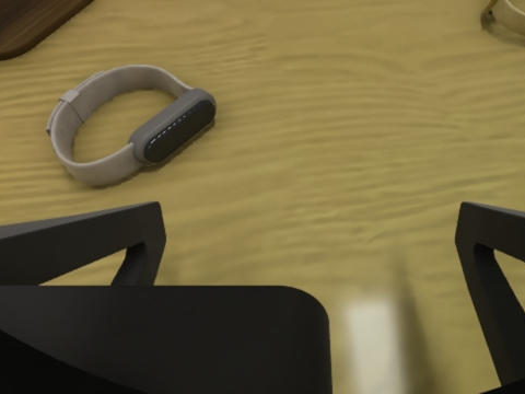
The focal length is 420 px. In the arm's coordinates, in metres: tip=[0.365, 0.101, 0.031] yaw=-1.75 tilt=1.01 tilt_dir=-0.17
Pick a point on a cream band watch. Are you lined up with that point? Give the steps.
Cream band watch: at (503, 9)
Going straight down, the gripper lands at: (311, 280)
Offset right in the image ≈ 0.111 m
Offset up in the image ≈ 0.159 m
Image right, in the arm's axes = (cos(yaw), sin(yaw)) = (cos(-1.75), sin(-1.75)) = (-0.178, -0.984)
Image up, in the arm's axes = (-sin(yaw), cos(yaw)) = (0.984, -0.178)
Move = offset right × image right + offset up × image up = 0.111 × (-0.178, -0.984) + 0.159 × (0.984, -0.178) = (0.137, -0.138) m
Target = tip + move = (0.365, 0.101) + (0.137, -0.138) = (0.502, -0.037) m
Length of the move = √(0.137² + (-0.138)²) = 0.194 m
Lined up (within 0.02 m)? 0.194 ≥ 0.02, so no
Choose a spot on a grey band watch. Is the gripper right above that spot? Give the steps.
Grey band watch: at (195, 114)
Going straight down, the gripper lands at: (311, 280)
Offset right in the image ≈ -0.057 m
Offset up in the image ≈ 0.079 m
Image right, in the arm's axes = (cos(yaw), sin(yaw)) = (cos(-1.75), sin(-1.75)) = (-0.178, -0.984)
Image up, in the arm's axes = (-sin(yaw), cos(yaw)) = (0.984, -0.178)
Move = offset right × image right + offset up × image up = -0.057 × (-0.178, -0.984) + 0.079 × (0.984, -0.178) = (0.088, 0.042) m
Target = tip + move = (0.365, 0.101) + (0.088, 0.042) = (0.453, 0.143) m
Length of the move = √(0.088² + 0.042²) = 0.098 m
Lined up (within 0.02 m)? 0.098 ≥ 0.02, so no
